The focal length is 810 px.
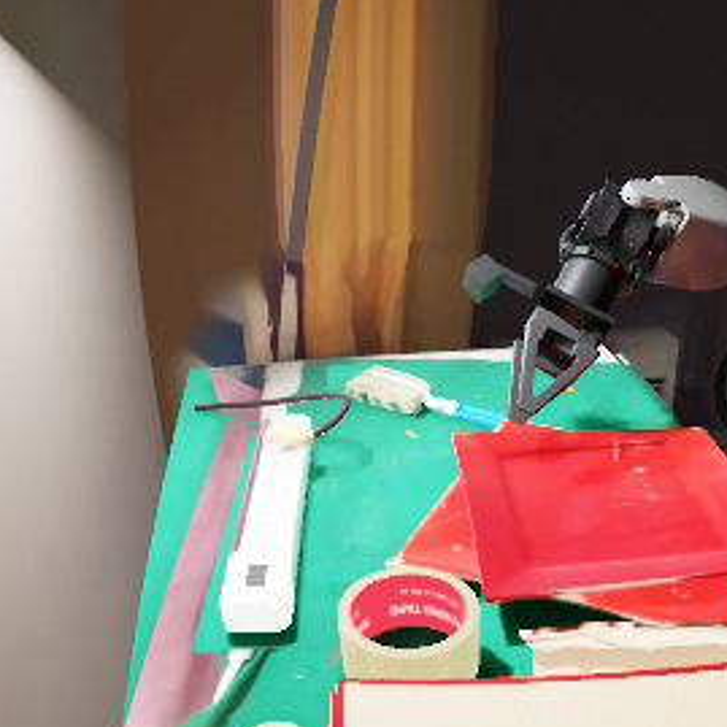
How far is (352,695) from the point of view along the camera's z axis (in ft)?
1.292

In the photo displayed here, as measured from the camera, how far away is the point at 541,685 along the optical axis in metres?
0.389

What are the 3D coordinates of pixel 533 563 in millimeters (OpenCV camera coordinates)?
(124, 149, 581)

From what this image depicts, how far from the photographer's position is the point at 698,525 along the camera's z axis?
2.000ft

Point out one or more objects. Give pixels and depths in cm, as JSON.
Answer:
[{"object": "beige tape roll", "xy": [441, 612], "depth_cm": 54.1}, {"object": "white power strip", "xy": [263, 587], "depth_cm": 56.3}]

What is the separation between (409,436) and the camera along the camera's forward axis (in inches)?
32.33

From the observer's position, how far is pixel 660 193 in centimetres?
72.6

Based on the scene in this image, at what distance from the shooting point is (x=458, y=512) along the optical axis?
660 millimetres

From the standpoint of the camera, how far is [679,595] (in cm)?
54.1

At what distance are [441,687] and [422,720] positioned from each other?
2.5cm

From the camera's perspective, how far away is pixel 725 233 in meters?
0.735

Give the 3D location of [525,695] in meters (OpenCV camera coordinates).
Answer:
(0.078, 0.169, 0.383)
